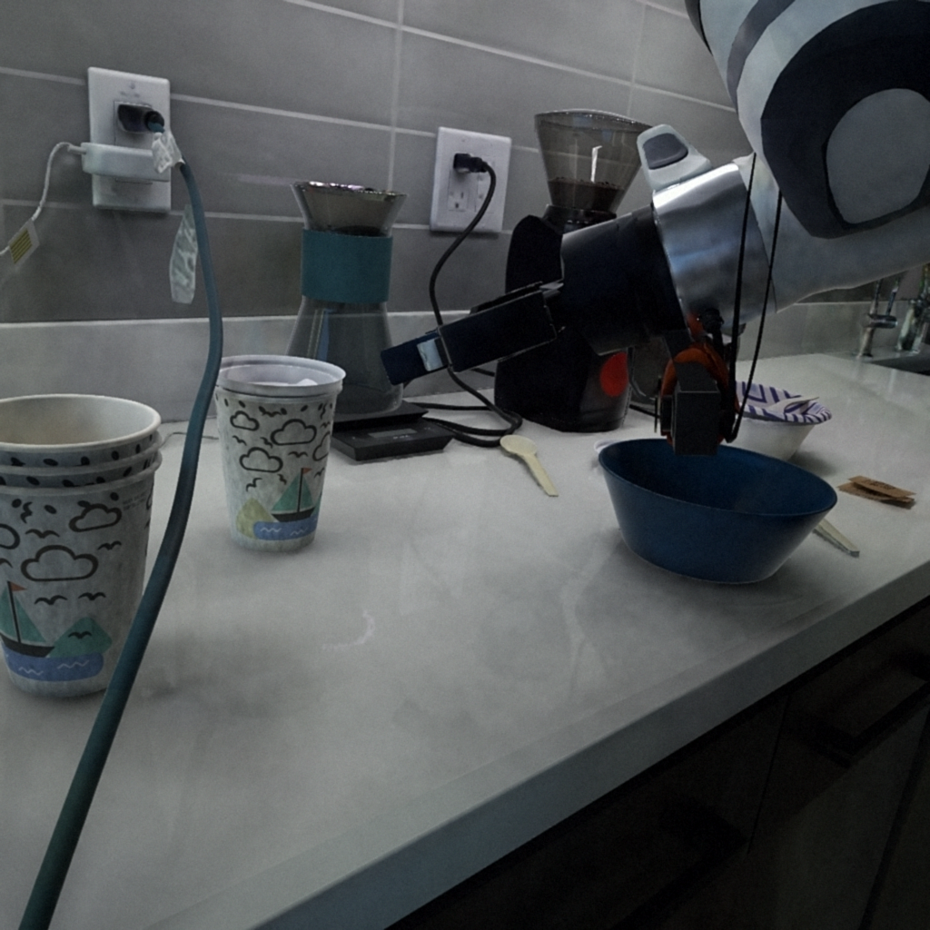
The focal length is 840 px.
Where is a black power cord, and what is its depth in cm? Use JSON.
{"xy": [489, 432], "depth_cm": 90.8}
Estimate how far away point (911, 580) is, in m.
0.678
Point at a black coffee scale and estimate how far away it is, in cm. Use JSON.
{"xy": [395, 434], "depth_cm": 82.2}
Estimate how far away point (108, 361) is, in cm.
78.7
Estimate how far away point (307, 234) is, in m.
0.807
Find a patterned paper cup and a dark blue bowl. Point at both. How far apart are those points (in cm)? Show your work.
Patterned paper cup: at (281, 446), depth ≈ 55.1 cm
Dark blue bowl: at (740, 517), depth ≈ 56.0 cm
Gap across the image ≈ 30.7 cm
Depth gap = 56.0 − 55.1 = 0.9 cm
Straight-line distance = √(gap across the image² + depth gap²) = √(30.7² + 0.9²) = 30.7 cm
